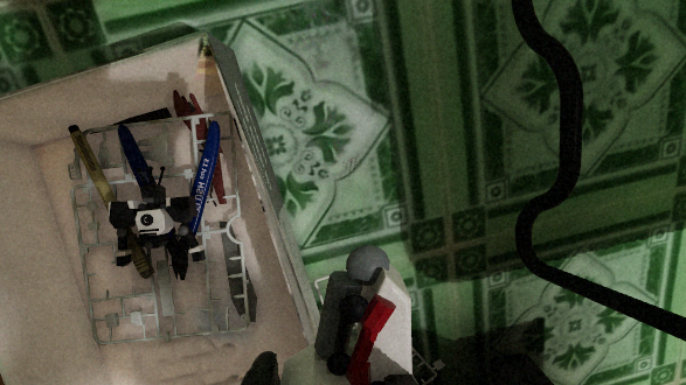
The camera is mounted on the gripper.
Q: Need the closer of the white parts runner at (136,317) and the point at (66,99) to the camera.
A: the point at (66,99)
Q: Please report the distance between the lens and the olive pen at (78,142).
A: 0.285 m
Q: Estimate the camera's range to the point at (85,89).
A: 0.248 m
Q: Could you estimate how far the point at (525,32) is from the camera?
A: 0.324 m
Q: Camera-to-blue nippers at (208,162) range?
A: 0.294 m
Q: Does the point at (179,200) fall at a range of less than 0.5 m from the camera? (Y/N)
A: Y
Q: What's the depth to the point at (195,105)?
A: 0.301 m
